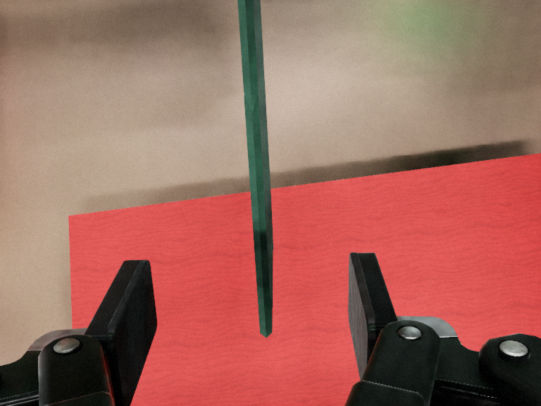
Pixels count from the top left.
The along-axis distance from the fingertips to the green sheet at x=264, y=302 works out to 2 cm.
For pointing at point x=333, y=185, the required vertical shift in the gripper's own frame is down.
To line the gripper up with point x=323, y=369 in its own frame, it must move 25 cm down.
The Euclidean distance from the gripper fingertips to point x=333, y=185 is 43 cm.
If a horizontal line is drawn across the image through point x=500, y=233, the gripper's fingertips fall below it.
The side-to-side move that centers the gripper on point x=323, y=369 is 5 cm to the right.
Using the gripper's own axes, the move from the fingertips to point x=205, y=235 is 6 cm to the left, 16 cm down and 38 cm forward.
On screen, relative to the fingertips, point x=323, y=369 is lower.
